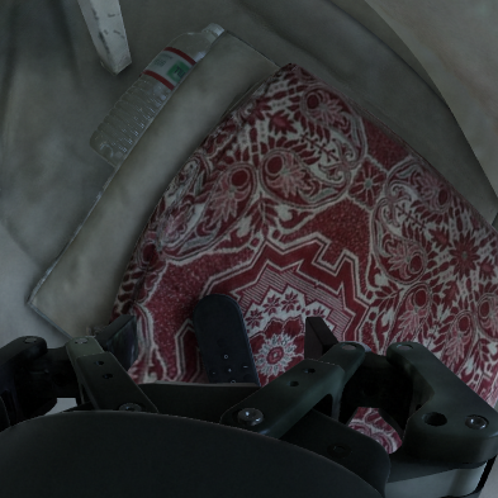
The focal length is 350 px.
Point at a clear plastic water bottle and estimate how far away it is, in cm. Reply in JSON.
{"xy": [133, 119], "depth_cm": 32.5}
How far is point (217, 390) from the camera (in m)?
0.09
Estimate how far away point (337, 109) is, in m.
0.30
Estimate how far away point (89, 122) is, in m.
0.39
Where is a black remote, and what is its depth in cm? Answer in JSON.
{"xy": [214, 345], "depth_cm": 24.6}
